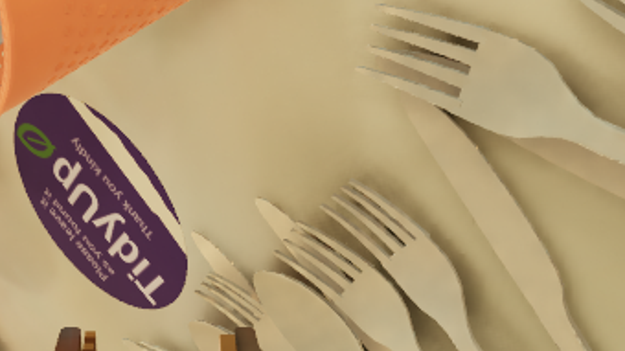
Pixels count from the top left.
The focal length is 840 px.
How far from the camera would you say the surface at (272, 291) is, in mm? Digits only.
326
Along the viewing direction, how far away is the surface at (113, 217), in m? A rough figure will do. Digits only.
0.39
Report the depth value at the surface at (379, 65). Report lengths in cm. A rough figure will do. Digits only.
25
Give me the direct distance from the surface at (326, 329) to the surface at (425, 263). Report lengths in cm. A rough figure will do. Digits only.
6
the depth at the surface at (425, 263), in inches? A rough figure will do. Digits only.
11
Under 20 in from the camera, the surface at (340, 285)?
Yep.
